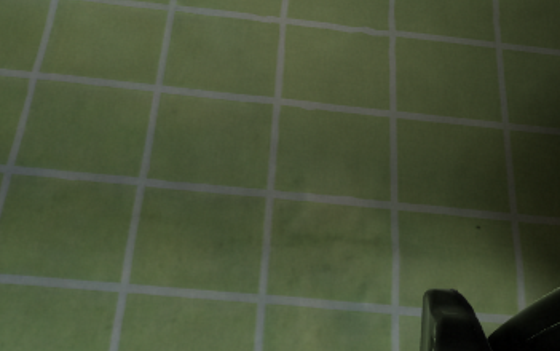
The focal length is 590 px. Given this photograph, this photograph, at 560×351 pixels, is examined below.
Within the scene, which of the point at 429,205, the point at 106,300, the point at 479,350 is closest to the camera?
the point at 479,350

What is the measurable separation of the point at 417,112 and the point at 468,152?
26 mm

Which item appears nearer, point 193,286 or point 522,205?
point 193,286

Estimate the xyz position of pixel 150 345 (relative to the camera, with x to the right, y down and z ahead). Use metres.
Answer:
(-0.043, 0.056, 0.199)

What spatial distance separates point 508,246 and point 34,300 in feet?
0.558

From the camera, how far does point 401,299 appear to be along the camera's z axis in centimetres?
21.0

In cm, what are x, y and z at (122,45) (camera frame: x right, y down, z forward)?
(-6.4, -5.3, 24.2)

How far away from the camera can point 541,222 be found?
226 mm

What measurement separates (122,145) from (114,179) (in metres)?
0.014

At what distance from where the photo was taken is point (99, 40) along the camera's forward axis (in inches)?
9.52

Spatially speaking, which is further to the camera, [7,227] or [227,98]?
[227,98]

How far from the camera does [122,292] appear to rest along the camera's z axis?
205 mm

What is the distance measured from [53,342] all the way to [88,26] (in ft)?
0.408

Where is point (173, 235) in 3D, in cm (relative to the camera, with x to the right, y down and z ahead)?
(-3.8, 2.1, 21.3)

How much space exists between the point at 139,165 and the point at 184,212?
2.5cm

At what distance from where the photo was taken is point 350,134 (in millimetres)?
234

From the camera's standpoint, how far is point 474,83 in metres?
0.248

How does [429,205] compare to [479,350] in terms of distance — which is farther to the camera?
[429,205]

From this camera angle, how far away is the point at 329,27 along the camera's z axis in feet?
0.829

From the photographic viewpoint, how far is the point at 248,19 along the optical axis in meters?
0.251

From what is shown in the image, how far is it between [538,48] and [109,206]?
0.632 ft

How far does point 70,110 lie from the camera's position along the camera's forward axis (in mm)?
229

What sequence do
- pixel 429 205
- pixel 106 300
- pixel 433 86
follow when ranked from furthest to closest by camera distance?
pixel 433 86
pixel 429 205
pixel 106 300
